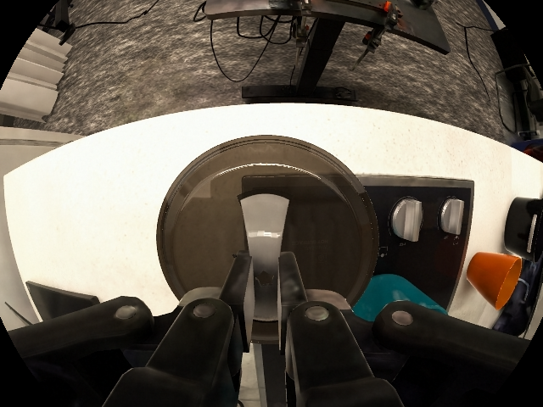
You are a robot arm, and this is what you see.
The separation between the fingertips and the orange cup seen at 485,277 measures 31 cm.
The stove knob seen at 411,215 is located 16 cm from the end effector's fingertips.
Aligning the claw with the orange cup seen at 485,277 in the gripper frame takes 29 cm right and 8 cm down.
